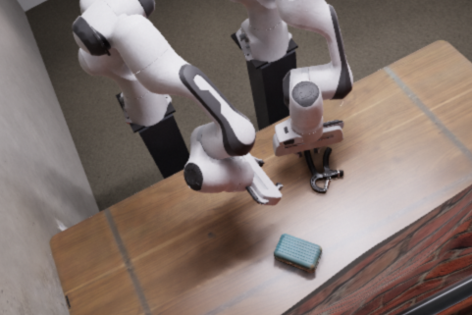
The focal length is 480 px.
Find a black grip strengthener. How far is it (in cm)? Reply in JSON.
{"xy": [309, 161], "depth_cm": 149.4}
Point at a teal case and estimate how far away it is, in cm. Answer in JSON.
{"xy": [296, 254], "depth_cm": 133.8}
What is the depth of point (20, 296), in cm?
121.9
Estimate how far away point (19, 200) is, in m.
1.557
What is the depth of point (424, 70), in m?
1.572
